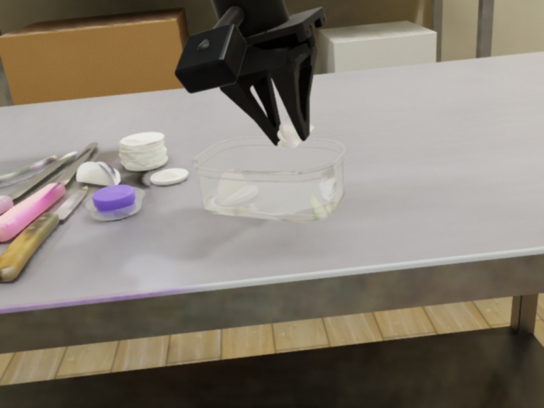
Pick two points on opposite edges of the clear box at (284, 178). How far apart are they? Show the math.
Actual size ≈ 13.3 cm
Edges: (197, 175), (343, 181)
Apparent size = √((343 - 197)² + (181 - 175)²) = 146 px
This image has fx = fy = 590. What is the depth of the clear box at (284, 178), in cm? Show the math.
Distance from the camera = focal length × actual size / apparent size = 590 × 13.3 / 146 = 53.7 cm
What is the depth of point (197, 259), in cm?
47.0
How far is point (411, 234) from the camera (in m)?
0.478
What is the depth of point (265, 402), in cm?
114.9
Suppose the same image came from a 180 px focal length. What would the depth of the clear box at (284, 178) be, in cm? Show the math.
Distance from the camera = focal length × actual size / apparent size = 180 × 13.3 / 146 = 16.4 cm
